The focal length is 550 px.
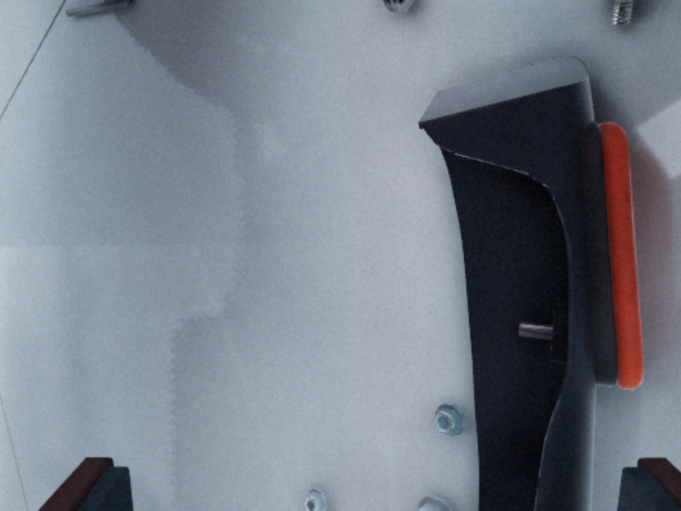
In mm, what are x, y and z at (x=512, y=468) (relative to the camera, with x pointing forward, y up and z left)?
(209, -81, -66)

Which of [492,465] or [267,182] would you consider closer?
[492,465]

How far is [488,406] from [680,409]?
0.063 meters

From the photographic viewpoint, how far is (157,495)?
0.360 m

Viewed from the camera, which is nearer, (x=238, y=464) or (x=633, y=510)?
(x=633, y=510)

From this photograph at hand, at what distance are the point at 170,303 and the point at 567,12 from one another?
268mm

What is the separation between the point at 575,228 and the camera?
149mm

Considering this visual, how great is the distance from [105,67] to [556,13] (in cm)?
31.0

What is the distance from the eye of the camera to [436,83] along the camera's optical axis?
0.751ft

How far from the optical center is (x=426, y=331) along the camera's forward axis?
235 millimetres

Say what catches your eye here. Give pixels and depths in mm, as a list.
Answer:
- black side cover [514, 182]: 202 mm

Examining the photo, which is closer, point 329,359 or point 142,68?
point 329,359

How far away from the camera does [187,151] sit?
33.2 centimetres

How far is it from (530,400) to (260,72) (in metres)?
0.209

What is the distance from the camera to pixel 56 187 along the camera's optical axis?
43.3 centimetres

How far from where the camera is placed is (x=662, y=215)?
17.9 centimetres

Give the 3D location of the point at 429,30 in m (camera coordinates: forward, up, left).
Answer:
(0.230, 0.095, -0.038)

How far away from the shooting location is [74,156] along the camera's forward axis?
415mm
